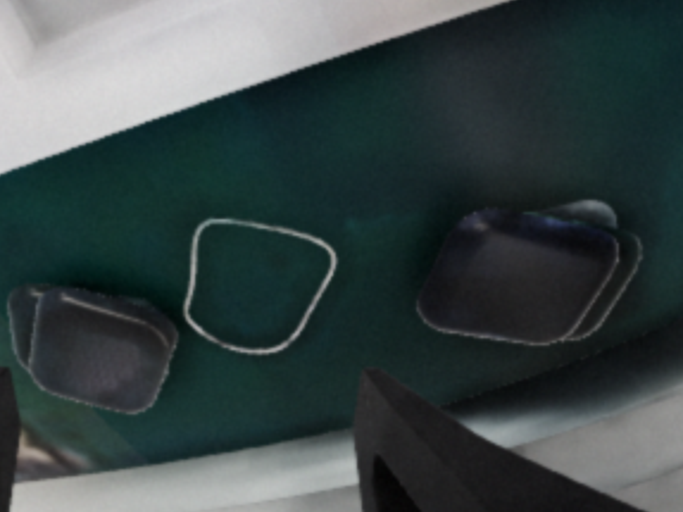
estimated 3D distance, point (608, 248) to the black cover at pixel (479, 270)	32 mm
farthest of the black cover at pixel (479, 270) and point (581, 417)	point (581, 417)
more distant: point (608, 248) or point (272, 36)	point (608, 248)
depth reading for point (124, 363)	190 mm
